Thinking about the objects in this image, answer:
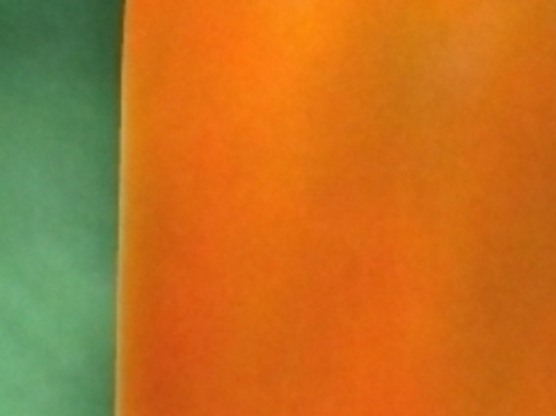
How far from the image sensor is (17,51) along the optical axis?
0.358 ft

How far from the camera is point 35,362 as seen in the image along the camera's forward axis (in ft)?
0.343

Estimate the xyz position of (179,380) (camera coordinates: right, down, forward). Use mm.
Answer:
(-5, 8, 80)

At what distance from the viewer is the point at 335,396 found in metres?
0.076

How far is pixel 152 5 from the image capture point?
3.27 inches

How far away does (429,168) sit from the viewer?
76 mm

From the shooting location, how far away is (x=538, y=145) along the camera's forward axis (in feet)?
0.253

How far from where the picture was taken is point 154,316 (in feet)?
0.267

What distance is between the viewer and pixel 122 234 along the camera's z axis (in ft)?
0.283

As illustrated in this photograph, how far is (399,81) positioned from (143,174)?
0.015m

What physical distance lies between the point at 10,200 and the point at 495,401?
0.042 m

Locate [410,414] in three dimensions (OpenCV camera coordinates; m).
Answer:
(0.006, 0.009, 0.076)

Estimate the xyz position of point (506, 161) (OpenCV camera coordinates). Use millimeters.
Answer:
(11, -2, 76)

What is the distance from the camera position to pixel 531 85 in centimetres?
7.7
